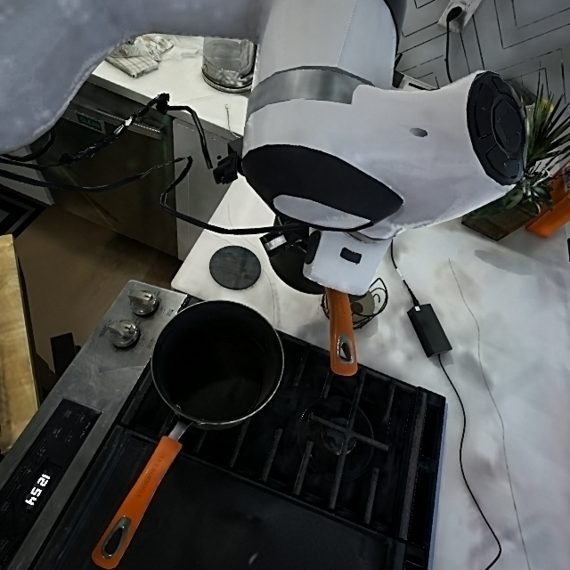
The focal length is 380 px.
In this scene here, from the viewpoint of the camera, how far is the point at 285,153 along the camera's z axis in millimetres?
222

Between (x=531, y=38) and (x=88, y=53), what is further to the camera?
(x=531, y=38)

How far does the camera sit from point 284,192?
0.24 m

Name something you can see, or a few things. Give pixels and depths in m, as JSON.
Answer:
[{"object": "potted green plant", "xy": [498, 221], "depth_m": 0.990}, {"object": "striped towel", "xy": [133, 64], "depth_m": 1.075}, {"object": "range knob", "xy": [120, 332], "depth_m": 0.685}, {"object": "dark pot", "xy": [219, 378], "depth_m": 0.674}, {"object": "black power adapter", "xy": [428, 337], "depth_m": 0.808}, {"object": "cast iron grate", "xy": [288, 490], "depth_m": 0.628}]

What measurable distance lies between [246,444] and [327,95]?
0.61 meters

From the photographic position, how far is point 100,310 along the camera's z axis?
165.8cm

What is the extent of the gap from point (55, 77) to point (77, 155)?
5.9 cm

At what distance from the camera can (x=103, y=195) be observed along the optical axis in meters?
1.53

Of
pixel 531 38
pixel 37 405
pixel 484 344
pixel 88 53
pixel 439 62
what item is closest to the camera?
pixel 88 53

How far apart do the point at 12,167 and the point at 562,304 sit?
79.35 inches

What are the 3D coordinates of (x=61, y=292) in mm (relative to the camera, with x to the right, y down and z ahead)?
(-968, 33, 1661)

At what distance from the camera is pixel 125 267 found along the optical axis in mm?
1783

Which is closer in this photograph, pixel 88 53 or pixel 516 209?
pixel 88 53

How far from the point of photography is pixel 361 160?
8.84 inches

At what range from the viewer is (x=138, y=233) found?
167.8 cm

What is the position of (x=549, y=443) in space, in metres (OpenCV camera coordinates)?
(0.538, 0.324, 0.779)

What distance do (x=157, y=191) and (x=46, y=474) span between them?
1.04m

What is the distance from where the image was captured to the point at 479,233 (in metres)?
1.05
